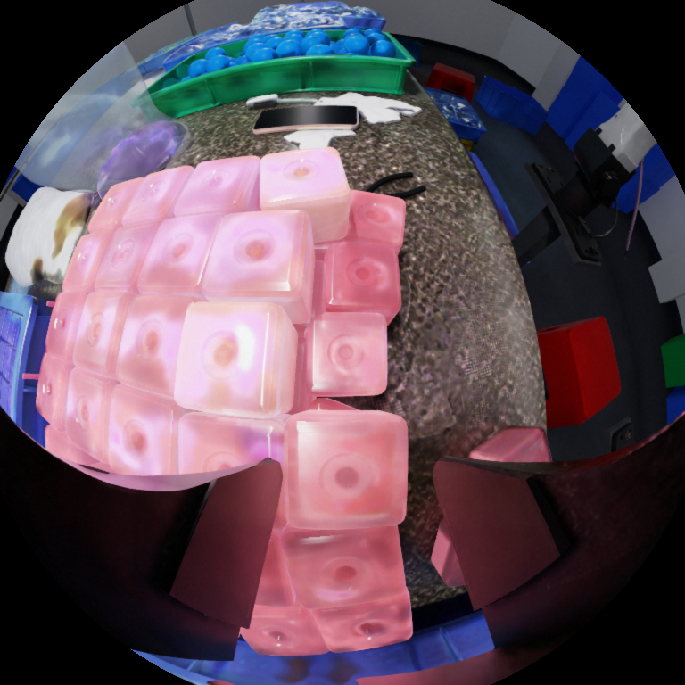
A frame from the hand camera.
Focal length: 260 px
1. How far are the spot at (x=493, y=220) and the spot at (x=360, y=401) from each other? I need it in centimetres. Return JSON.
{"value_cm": 27.5}
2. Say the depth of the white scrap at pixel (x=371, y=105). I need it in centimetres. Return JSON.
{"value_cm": 30.6}
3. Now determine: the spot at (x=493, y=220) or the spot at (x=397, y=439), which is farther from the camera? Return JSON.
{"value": "spot at (x=493, y=220)"}
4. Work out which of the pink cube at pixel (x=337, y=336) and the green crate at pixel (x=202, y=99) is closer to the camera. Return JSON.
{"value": "pink cube"}
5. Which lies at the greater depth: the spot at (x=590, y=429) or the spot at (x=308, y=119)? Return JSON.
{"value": "spot at (x=590, y=429)"}
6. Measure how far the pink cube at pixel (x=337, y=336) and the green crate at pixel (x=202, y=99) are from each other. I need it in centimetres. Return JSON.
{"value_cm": 57.1}
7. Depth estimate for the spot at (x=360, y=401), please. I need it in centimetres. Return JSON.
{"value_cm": 21.4}
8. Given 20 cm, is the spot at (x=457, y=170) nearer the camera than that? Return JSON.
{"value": false}
